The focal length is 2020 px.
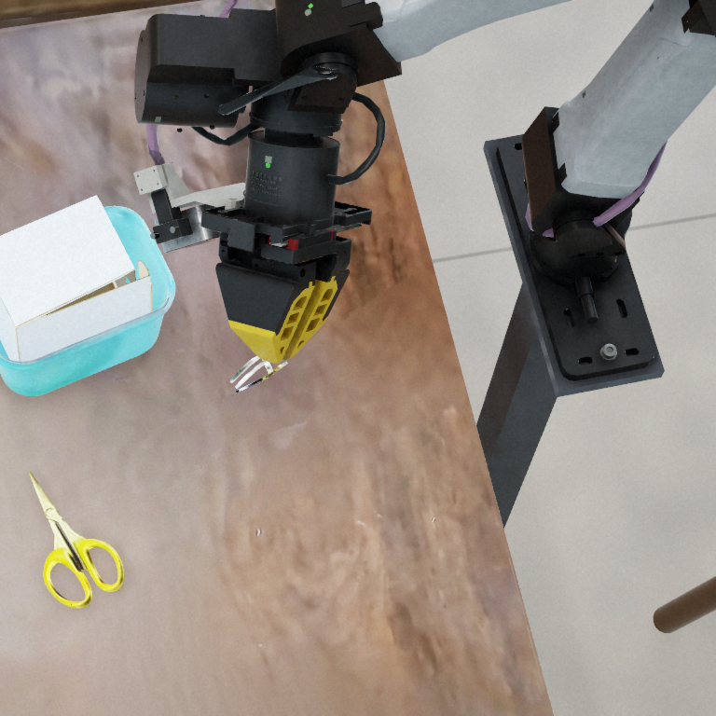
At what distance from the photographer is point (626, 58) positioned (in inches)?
49.49

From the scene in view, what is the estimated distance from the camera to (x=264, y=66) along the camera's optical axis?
120.3cm

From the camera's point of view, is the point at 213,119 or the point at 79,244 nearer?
the point at 213,119

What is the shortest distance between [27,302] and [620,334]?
0.426m

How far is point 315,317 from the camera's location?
1.297 m

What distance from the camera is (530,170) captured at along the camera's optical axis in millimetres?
1380

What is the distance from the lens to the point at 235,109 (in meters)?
1.199

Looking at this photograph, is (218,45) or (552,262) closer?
(218,45)

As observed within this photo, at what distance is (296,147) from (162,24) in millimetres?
111

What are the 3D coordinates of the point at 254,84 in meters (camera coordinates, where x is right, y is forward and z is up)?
(-0.061, 1.202, 0.162)

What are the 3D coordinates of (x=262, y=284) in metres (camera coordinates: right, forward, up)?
(-0.059, 1.258, 0.045)

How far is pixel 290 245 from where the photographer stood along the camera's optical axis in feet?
4.043

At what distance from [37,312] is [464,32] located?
357 mm

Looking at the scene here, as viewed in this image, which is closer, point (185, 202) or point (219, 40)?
point (219, 40)

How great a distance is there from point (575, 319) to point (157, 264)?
0.998 ft

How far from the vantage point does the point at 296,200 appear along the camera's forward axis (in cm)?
124.6

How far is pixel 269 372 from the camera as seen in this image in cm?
130.5
